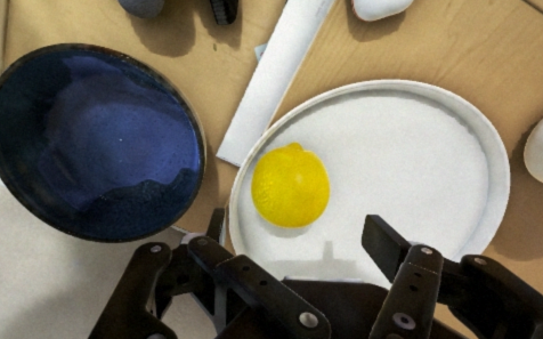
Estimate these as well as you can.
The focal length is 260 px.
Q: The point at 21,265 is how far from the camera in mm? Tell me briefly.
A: Roughly 295 mm.
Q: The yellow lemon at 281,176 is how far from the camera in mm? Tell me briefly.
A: Roughly 195 mm.
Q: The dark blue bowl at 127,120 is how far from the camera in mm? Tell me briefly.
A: Roughly 255 mm.
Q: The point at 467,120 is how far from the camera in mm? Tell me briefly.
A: Roughly 242 mm.
